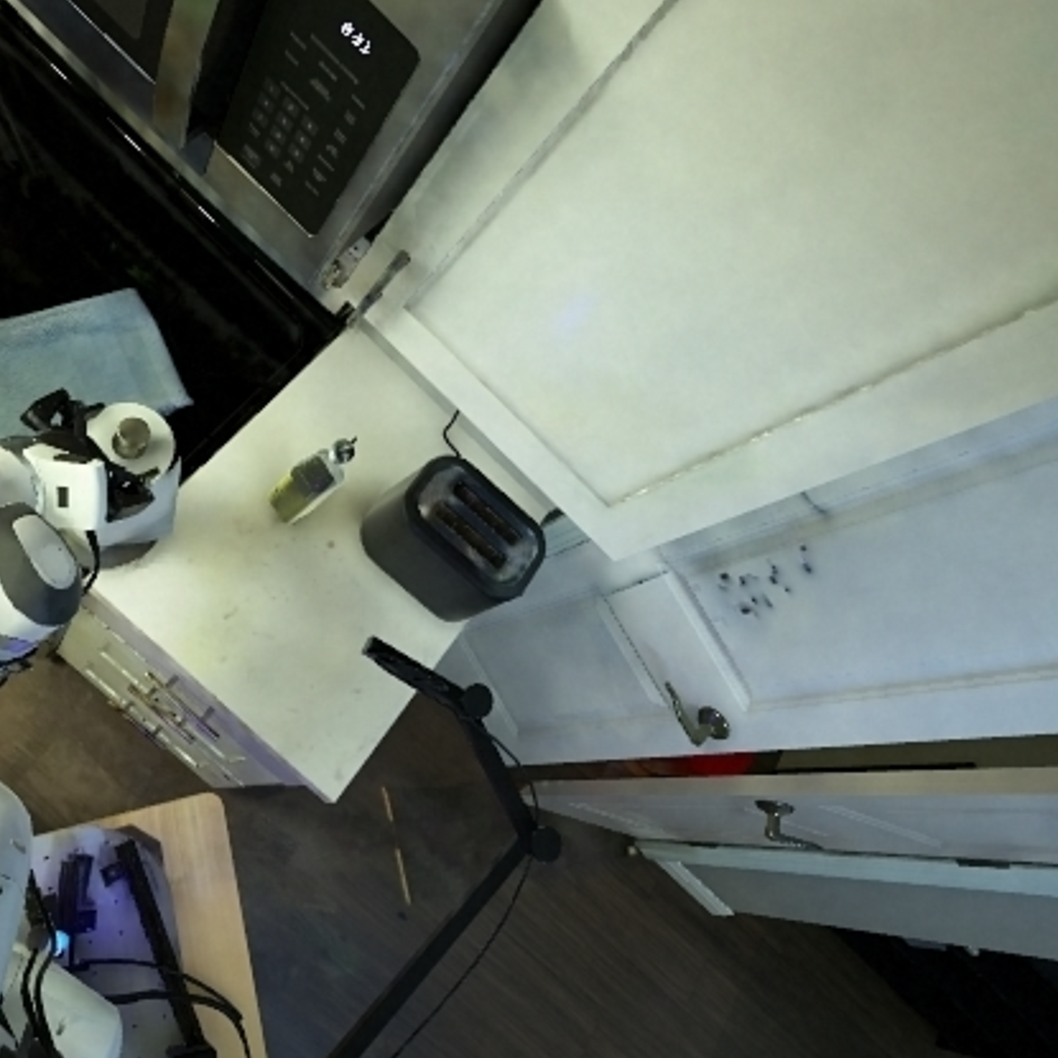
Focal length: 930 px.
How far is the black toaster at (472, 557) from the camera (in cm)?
142.9
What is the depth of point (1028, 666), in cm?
115.1
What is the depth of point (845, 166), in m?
0.63
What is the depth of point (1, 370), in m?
1.33
